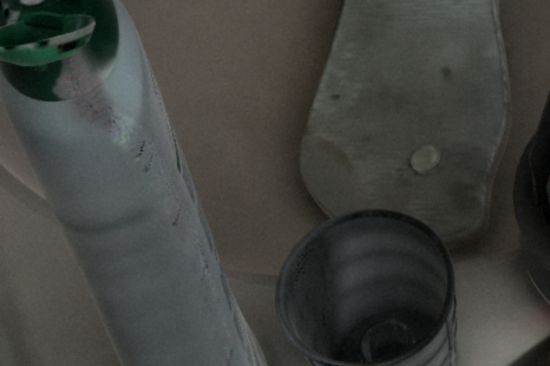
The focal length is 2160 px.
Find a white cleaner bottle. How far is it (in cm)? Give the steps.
Location: (207, 346)
Opposite edges: (64, 237), (194, 186)
Size in the image = √((194 − 64)² + (237 − 186)²) = 140 px
True size ≈ 4.4 cm
Distance = focal length × true size ÷ size in the image = 2160 × 4.4 ÷ 140 = 67.9 cm
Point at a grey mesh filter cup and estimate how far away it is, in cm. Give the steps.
Location: (380, 334)
Opposite edges: (277, 315), (455, 315)
Size in the image = 455 − 277 = 178 px
True size ≈ 6.3 cm
Distance = focal length × true size ÷ size in the image = 2160 × 6.3 ÷ 178 = 76.4 cm
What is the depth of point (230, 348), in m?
0.730
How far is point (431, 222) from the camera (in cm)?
100.2
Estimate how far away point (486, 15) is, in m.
1.060
